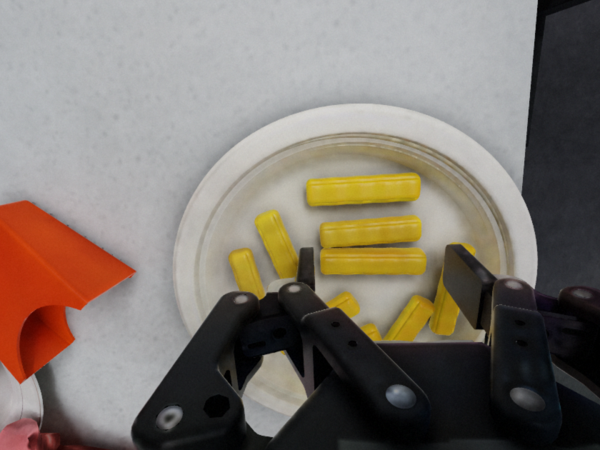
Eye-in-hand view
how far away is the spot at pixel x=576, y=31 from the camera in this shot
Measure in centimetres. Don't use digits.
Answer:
ninety centimetres
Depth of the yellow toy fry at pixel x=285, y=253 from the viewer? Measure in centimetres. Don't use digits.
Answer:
seventeen centimetres
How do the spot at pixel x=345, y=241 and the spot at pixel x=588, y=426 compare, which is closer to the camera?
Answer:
the spot at pixel x=588, y=426
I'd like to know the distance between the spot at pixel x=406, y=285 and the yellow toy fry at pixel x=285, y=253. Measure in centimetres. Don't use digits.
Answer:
seven centimetres
